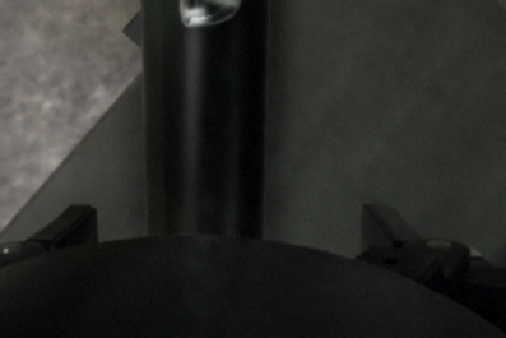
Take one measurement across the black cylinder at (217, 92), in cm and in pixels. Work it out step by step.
Real size ~ 3.8 cm
Edge pixels: (142, 92), (267, 92)
Size in the image = 267 - 142 = 125 px
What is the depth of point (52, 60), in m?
1.145
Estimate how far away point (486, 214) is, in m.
0.252
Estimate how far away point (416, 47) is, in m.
0.234
